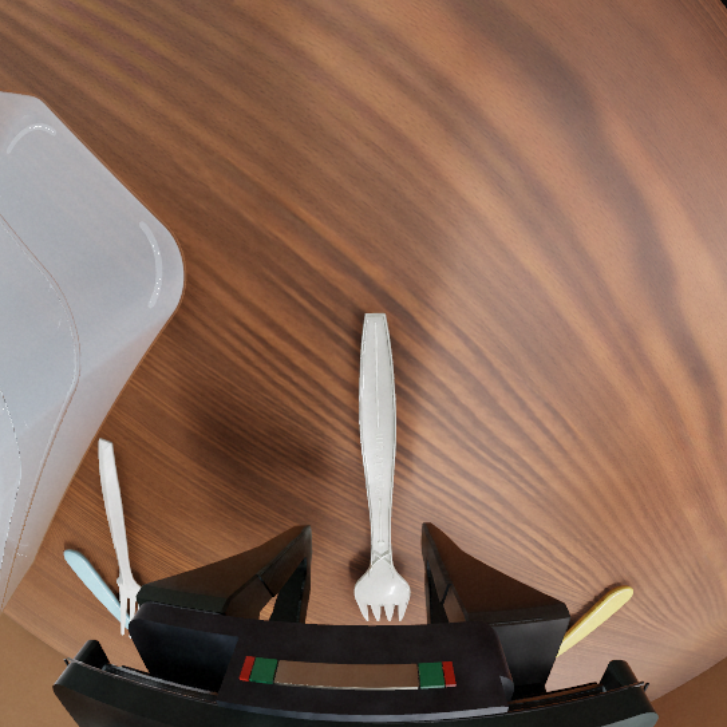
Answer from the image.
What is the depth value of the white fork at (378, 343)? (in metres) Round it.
0.13 m
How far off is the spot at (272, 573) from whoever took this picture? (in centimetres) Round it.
9 cm
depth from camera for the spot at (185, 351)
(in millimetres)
142 mm
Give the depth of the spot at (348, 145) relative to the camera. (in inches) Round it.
4 in
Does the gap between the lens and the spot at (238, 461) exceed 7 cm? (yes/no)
yes
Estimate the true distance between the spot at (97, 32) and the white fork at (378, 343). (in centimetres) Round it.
16 cm
